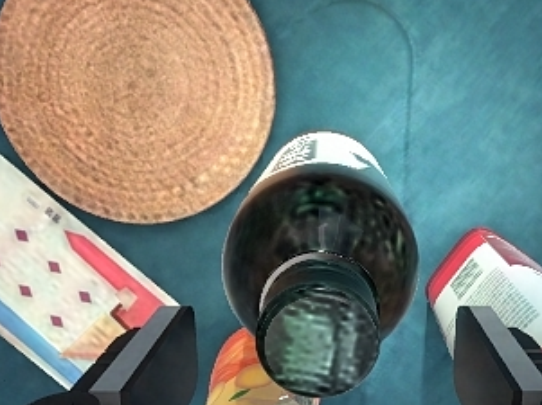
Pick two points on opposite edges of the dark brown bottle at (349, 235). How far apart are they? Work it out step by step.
Actual span ≈ 5.7 cm
Opposite edges: (228, 232), (415, 237)
Apparent span = √((415 - 228)² + (237 - 232)²) = 187 px
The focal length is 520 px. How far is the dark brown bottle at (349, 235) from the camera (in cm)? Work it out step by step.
Distance = focal length × actual span / apparent span = 520 × 5.7 / 187 = 15.9 cm
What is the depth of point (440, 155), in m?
0.30
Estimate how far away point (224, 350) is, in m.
0.30
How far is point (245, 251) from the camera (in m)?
0.15
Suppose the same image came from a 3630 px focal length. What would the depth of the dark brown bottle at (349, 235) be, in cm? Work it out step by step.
Distance = focal length × actual span / apparent span = 3630 × 5.7 / 187 = 110.6 cm
